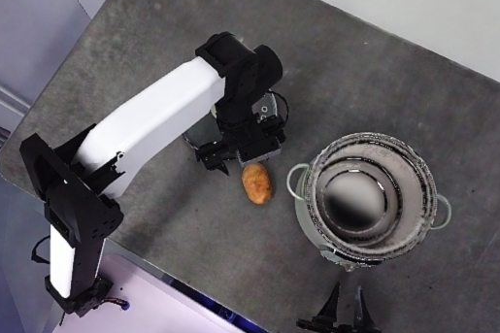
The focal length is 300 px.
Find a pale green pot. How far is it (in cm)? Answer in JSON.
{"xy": [351, 225], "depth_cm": 62.9}
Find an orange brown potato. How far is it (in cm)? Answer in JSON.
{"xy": [252, 182], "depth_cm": 63.7}
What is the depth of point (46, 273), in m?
1.40
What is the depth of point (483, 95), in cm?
72.5
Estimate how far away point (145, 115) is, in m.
0.32
